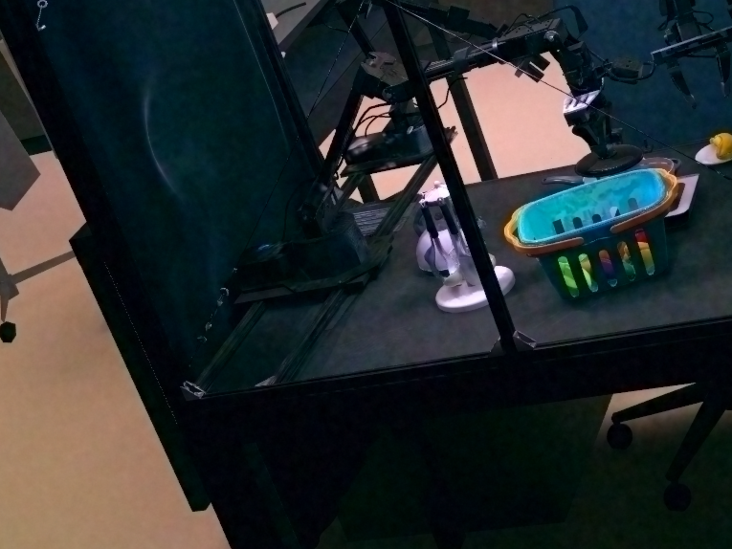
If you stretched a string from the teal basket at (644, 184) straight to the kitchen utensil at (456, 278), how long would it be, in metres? 0.35
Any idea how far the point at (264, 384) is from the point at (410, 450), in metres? 0.80
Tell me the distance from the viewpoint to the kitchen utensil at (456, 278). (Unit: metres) 3.05
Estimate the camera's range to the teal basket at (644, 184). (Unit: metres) 2.98
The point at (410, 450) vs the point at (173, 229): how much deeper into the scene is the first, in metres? 0.58
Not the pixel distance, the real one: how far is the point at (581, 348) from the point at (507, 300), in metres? 0.28
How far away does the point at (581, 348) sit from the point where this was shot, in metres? 2.77
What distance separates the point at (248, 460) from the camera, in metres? 3.10
